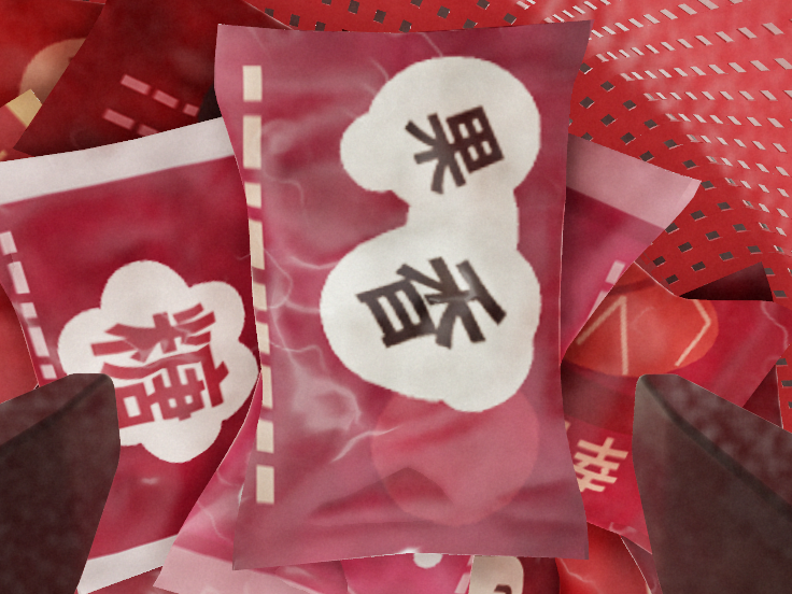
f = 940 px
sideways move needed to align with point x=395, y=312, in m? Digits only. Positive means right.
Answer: 0.001
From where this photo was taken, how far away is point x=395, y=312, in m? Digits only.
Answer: 0.134
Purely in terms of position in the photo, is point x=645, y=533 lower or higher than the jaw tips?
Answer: lower
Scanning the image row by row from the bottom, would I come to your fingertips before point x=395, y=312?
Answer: yes
